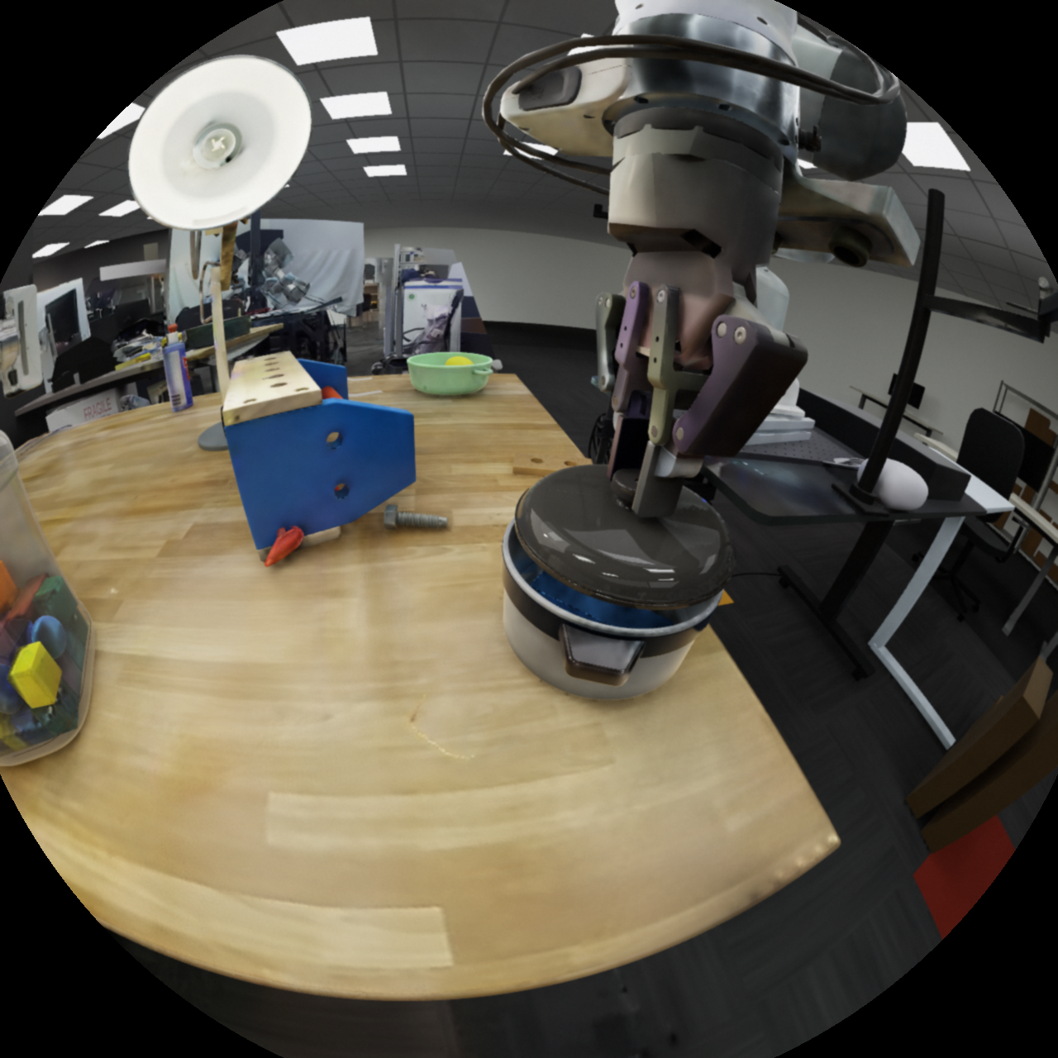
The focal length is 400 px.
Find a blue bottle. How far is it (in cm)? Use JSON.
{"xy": [170, 353], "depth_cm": 50.9}
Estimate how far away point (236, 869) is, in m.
0.09
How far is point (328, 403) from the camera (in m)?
0.24
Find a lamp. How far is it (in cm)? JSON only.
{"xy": [257, 177], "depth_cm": 20.1}
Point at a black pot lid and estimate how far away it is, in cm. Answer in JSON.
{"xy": [637, 567], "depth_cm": 16.7}
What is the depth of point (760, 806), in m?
0.14
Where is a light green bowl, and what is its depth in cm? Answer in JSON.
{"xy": [446, 380], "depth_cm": 62.3}
